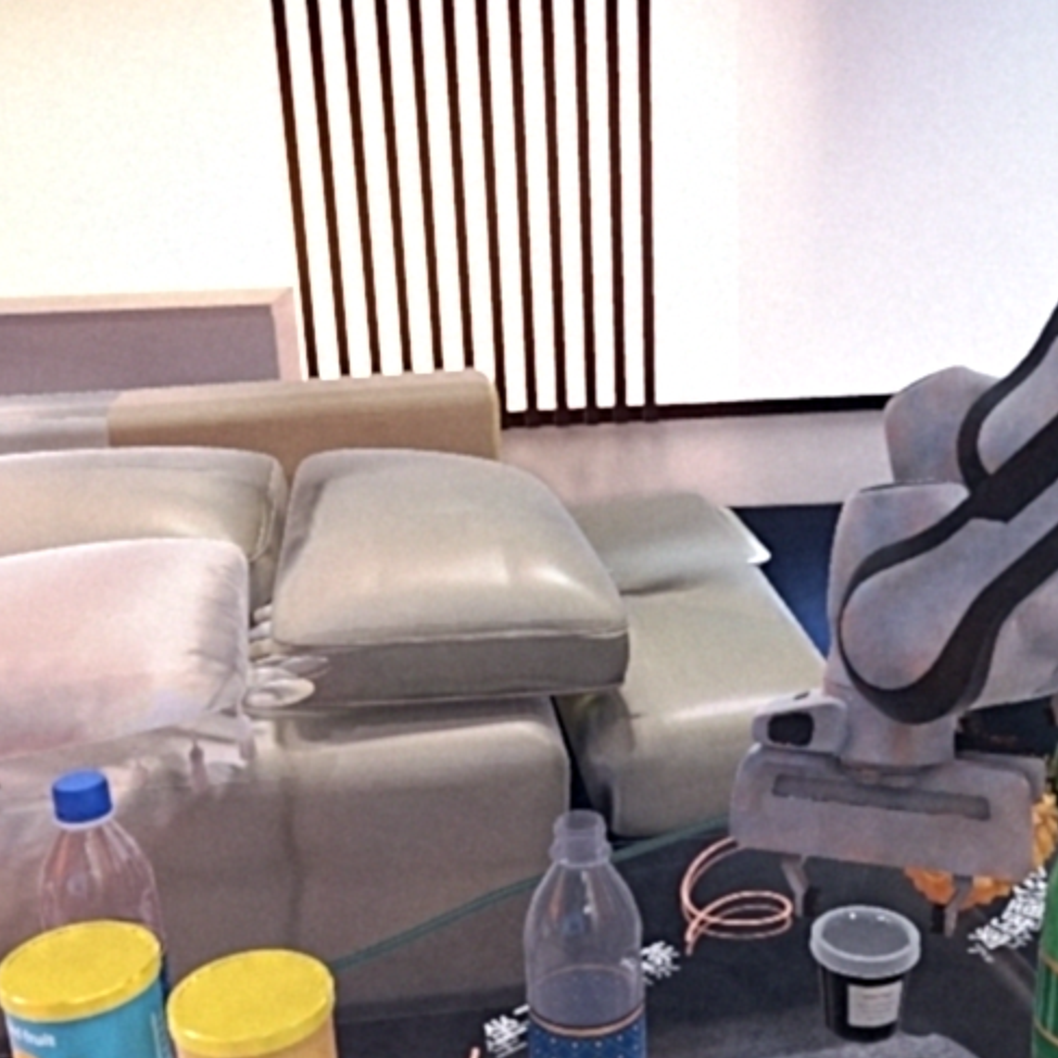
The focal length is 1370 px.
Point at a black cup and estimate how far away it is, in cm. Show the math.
Pixel: (865, 1004)
Opposite edges: (821, 1001), (903, 1007)
Size in pixels = √((903 − 821)² + (1007 − 1001)²) = 82 px
Real size ≈ 5.3 cm
Depth = focal length × real size / size in pixels = 1370 × 5.3 / 82 = 88.5 cm
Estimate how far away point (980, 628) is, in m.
0.717
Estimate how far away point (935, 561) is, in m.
0.728
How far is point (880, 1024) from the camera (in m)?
0.892
